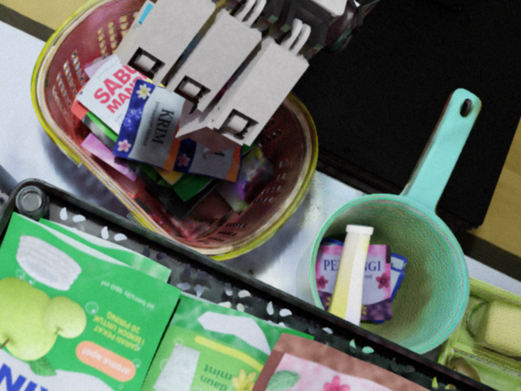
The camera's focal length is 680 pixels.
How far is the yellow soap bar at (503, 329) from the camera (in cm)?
72.2
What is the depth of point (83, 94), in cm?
67.9
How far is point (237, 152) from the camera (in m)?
0.676
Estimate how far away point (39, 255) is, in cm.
41.8
